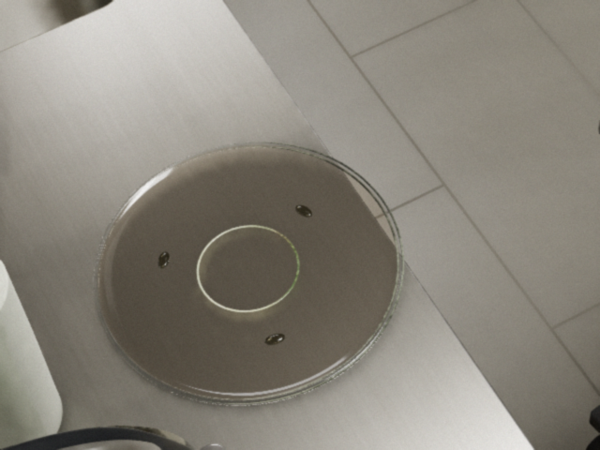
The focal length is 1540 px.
[INFO] distance from the glass turntable near column 274, row 262 to the surface at column 577, row 382: 1.0 m
[INFO] distance from the surface at column 307, row 29 to the surface at column 304, row 422: 1.5 m
[INFO] distance from the surface at column 177, row 93 to the surface at column 345, row 148: 1.1 m
[INFO] distance from the surface at column 468, row 292 to the surface at column 44, row 114: 1.0 m
[INFO] camera range to the glass turntable near column 274, row 262: 1.3 m
[INFO] nearer the camera, the surface at column 577, row 382 or the surface at column 44, row 114: the surface at column 44, row 114
[INFO] which nearer the surface at column 468, row 292 vs the surface at column 177, row 93: the surface at column 177, row 93
